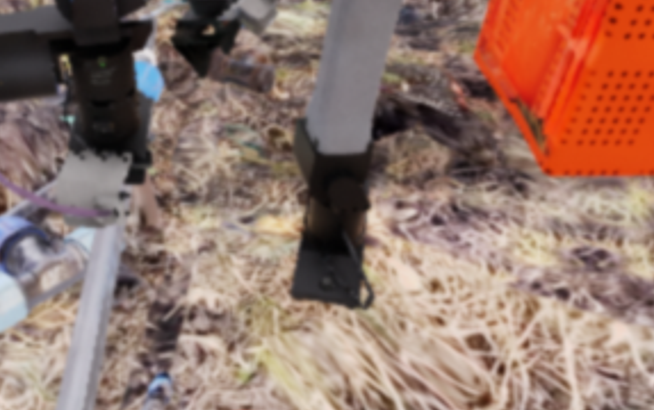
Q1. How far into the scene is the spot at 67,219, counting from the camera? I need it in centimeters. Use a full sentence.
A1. The z-distance from the camera to the spot at 67,219 is 60.7 centimeters.

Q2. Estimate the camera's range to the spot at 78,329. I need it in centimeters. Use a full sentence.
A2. From the lens, the spot at 78,329 is about 59.3 centimeters away.

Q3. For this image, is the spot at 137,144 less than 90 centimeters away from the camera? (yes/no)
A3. Yes

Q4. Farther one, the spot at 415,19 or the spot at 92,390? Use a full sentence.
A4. Between the spot at 415,19 and the spot at 92,390, the more distant from the lens is the spot at 415,19.

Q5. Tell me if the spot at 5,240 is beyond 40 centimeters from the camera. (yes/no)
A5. Yes

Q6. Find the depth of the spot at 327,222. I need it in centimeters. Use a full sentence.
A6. The distance between the lens and the spot at 327,222 is 78.4 centimeters.

